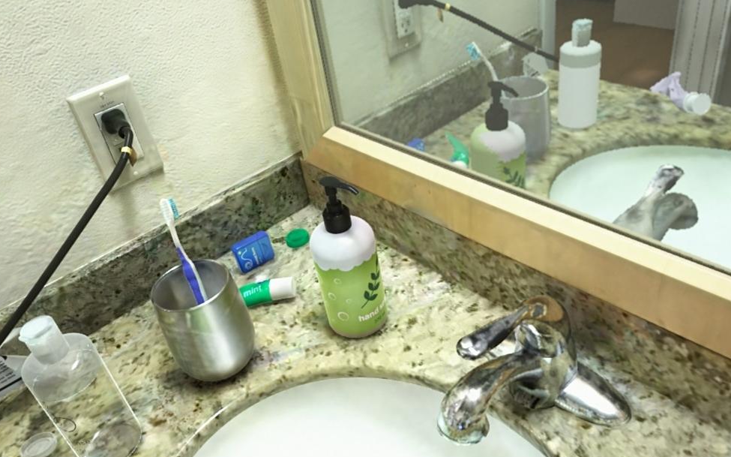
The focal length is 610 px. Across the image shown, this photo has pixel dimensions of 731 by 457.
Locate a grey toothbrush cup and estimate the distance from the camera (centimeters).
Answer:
(199,351), 59.1 centimeters

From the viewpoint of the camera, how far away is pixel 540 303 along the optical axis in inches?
19.80

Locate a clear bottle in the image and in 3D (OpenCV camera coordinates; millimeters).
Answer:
(69, 398), at (-246, 142, 509)

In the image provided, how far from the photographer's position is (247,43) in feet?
2.47

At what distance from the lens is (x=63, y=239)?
0.69 meters

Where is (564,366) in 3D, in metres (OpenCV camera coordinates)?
(0.174, 0.121, 0.529)

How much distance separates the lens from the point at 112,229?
0.72 m

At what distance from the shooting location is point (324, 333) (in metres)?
0.67

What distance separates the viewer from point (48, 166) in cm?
64.8

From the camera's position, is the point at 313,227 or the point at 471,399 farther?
the point at 313,227

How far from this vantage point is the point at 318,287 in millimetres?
734

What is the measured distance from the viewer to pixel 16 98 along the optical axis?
23.86 inches

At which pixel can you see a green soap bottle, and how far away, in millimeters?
(344, 269), 596 millimeters

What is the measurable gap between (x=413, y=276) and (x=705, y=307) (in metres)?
0.33

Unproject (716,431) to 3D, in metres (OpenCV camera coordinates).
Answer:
(0.293, 0.170, 0.504)

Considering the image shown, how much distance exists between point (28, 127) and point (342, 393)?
427mm

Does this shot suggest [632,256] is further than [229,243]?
No

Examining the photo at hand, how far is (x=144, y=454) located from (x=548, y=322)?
392 mm

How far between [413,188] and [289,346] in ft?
0.72

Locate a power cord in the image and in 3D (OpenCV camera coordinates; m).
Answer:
(113, 121), at (-0.266, -0.113, 0.646)

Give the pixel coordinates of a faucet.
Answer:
[546, 316]

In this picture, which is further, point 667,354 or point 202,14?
point 202,14
